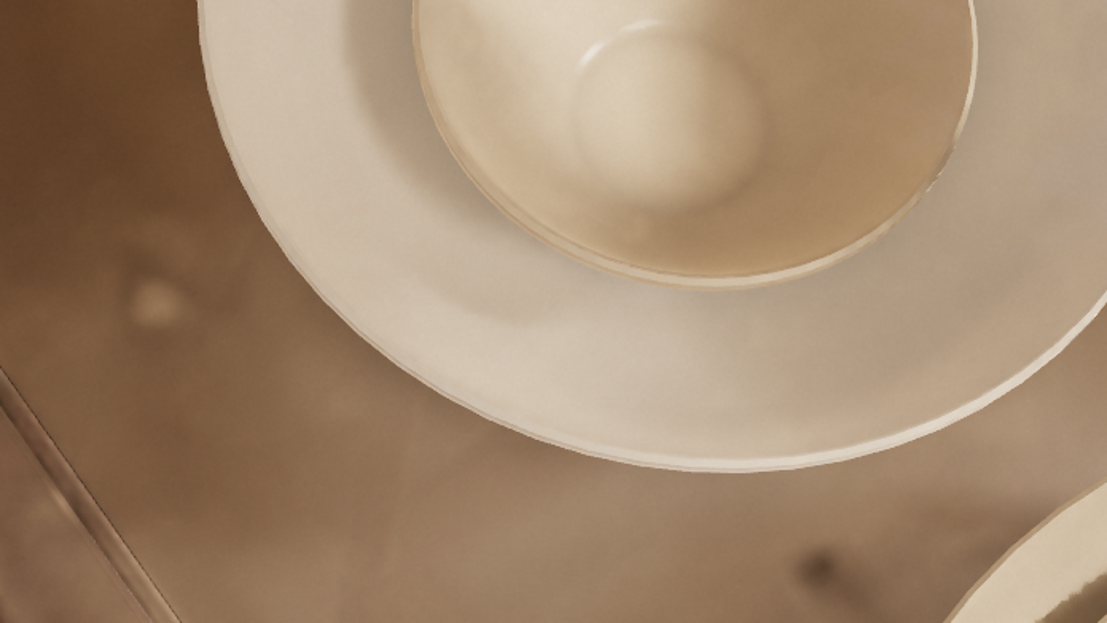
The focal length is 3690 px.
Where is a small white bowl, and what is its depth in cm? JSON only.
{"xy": [684, 117], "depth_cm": 68.6}
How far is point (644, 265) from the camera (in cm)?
63.8
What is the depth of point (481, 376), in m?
0.62
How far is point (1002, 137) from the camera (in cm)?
67.5
